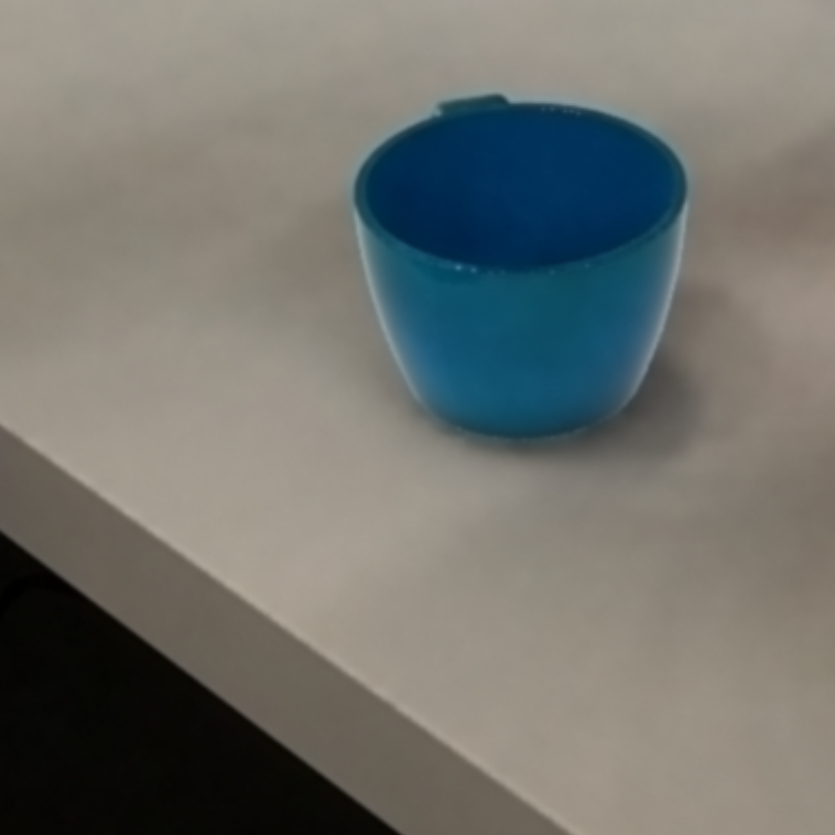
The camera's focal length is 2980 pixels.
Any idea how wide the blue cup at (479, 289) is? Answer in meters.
Around 0.055 meters across.
